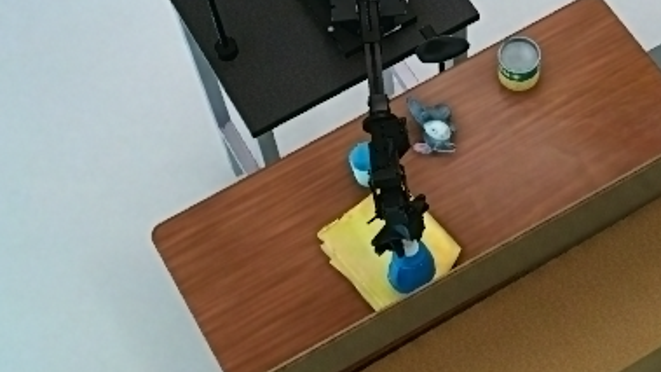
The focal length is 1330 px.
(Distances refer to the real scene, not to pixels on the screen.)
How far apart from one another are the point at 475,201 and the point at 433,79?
22.4 centimetres

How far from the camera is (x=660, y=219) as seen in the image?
1.977 meters

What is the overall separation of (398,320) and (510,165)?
34.2 cm

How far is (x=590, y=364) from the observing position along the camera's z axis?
1.891 metres

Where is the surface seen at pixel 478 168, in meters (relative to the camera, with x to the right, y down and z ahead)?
(0.226, -0.026, 2.020)

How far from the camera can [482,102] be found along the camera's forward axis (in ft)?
6.794

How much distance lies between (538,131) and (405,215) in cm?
41.3

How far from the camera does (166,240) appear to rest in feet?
6.630

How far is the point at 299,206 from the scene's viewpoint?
2.023 metres

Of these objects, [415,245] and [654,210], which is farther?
[654,210]

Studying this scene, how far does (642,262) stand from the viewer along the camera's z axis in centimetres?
194.9

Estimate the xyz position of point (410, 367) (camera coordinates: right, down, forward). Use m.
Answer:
(0.116, 0.261, 1.916)

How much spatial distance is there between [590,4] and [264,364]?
0.783m

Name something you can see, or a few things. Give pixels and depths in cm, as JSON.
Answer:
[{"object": "grey plush toy", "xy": [442, 128], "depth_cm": 202.1}]

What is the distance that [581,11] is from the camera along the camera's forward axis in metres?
2.126

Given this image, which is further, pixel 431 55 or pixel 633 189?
pixel 431 55

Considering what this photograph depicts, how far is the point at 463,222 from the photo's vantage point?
6.508 feet

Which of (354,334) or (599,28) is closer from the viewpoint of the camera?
(354,334)
